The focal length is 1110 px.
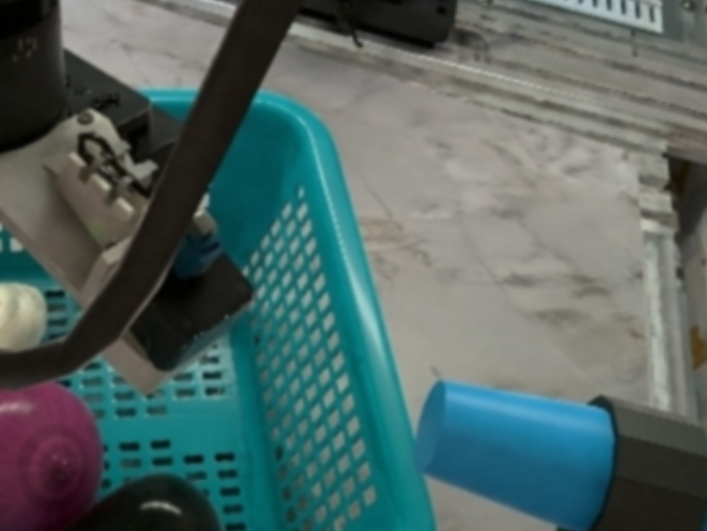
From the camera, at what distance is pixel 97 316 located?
0.220 metres

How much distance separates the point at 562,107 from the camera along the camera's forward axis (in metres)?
0.788

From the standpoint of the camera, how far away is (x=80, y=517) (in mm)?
462

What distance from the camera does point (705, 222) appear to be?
2.646 ft

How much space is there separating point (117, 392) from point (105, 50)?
24.9cm

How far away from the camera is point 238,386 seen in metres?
0.564

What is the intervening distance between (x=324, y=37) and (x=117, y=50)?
14.4cm

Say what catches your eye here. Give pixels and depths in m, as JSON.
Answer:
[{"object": "dark grey microphone stand", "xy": [648, 493], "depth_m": 0.252}]

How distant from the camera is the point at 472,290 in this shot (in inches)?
25.44

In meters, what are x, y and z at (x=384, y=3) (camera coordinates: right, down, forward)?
(0.020, -0.178, 0.750)

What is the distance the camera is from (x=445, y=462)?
25.3 centimetres

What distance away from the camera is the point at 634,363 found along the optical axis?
64.3 cm

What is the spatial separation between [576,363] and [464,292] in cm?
7.3

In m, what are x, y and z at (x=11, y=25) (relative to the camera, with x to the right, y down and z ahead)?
(-0.103, -0.072, 0.326)
